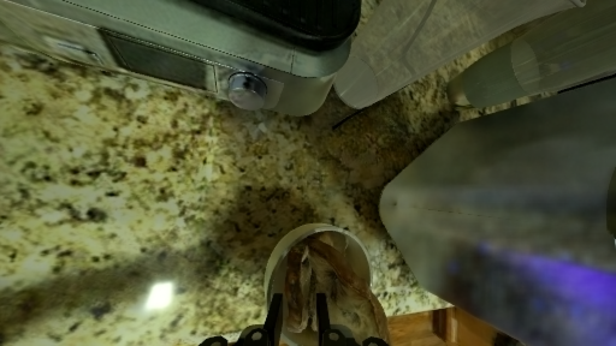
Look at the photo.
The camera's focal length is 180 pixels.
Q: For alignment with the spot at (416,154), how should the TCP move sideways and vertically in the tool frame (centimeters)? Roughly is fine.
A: right by 19cm / up by 15cm
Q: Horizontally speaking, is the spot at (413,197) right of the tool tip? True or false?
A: true
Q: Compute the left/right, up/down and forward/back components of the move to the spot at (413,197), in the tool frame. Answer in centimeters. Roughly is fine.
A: right by 12cm / up by 8cm / forward by 6cm
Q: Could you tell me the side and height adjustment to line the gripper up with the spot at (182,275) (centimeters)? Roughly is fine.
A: left by 12cm / up by 0cm
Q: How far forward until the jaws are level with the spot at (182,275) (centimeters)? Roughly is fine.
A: 4cm
